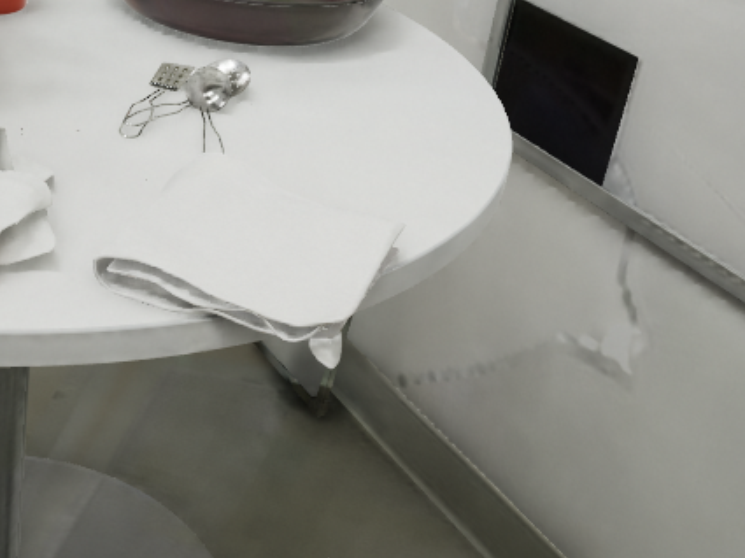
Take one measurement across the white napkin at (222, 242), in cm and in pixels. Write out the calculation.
Physical span ~ 15.2 cm
Opposite edges: (141, 214), (367, 292)
Span in pixels = sqrt((367 - 141)**2 + (292 - 214)**2) = 239 px
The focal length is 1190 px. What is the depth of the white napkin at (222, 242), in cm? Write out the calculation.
Distance from the camera = focal length * physical span / span in pixels = 1190 * 15.2 / 239 = 75.7 cm
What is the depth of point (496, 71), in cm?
148.9
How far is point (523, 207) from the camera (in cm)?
149.3
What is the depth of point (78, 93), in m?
0.99
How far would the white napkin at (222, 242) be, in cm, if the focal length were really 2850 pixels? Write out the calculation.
Distance from the camera = focal length * physical span / span in pixels = 2850 * 15.2 / 239 = 181.3 cm
